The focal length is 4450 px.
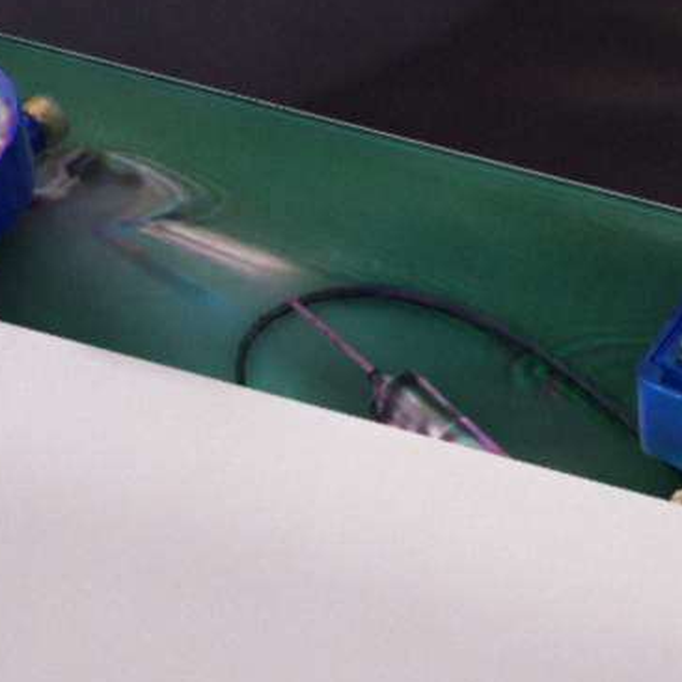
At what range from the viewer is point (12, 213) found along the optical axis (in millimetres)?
2110

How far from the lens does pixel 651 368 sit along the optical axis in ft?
6.603

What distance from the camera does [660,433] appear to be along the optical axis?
2034 millimetres

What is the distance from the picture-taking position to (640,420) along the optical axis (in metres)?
2.041

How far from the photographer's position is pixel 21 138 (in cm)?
209.2

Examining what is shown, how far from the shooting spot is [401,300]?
7.066ft

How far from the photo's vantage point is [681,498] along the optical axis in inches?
80.53
